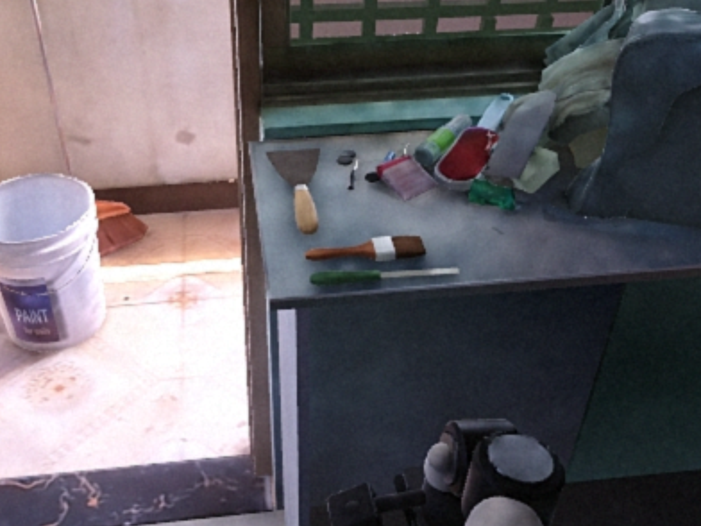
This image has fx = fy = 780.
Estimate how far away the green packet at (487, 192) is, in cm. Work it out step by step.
Real span ≈ 5.5 cm
Edges: (470, 189), (514, 198)
Span in the image = √((514 − 470)² + (198 − 189)²) = 45 px
Distance from the camera = focal length × real span / span in the image = 780 × 5.5 / 45 = 95.3 cm
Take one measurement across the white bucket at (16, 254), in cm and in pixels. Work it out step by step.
Real span ≈ 46.2 cm
Edges: (18, 177), (74, 344)
Span in the image = √((74 − 18)² + (344 − 177)²) = 176 px
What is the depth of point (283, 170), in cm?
104.2
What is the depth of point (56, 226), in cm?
213.4
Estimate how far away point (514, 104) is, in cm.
104.5
